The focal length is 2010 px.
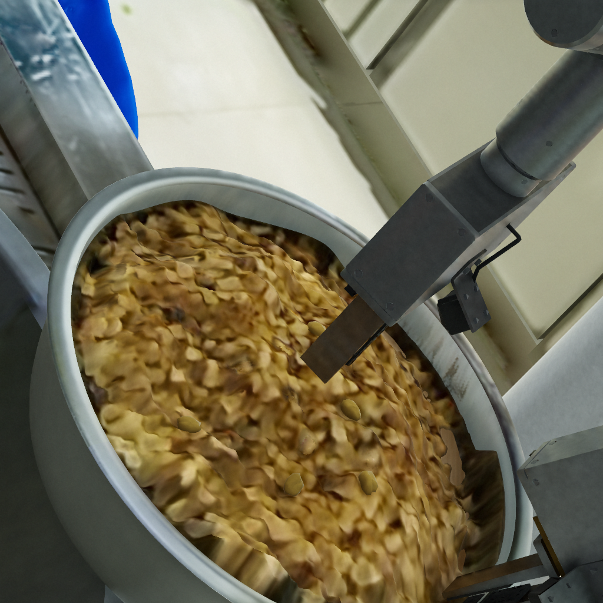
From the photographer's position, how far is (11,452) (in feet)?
4.527

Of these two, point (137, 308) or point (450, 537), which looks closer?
point (137, 308)

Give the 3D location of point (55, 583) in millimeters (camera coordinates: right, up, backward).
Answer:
(-161, -184, -1313)

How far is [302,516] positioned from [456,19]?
69.39 inches

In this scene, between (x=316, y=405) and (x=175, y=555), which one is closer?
(x=175, y=555)

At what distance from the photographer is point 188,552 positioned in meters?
1.183

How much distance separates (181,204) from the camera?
4.601 feet

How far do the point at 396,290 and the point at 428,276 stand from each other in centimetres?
2.3

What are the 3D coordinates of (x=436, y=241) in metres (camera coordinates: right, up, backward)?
(0.076, 0.034, -1.141)

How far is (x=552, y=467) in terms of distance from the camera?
3.999 ft

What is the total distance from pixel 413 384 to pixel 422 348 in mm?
51

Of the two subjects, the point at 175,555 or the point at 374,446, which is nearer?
the point at 175,555

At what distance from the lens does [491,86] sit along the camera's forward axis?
9.453ft

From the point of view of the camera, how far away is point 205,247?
1.372 meters

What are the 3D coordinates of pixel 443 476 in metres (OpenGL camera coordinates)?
(0.099, -0.122, -1.404)

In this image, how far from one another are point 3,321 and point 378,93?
68.84 inches

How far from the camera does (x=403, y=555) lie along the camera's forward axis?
4.278 ft

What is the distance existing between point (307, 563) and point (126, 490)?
12.9cm

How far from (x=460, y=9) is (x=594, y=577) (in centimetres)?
178.1

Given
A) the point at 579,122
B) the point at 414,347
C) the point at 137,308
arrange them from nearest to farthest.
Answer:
the point at 579,122 < the point at 137,308 < the point at 414,347

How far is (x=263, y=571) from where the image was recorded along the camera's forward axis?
3.952ft

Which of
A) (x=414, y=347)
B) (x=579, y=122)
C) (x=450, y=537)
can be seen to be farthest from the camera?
(x=414, y=347)

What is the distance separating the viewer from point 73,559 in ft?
4.319
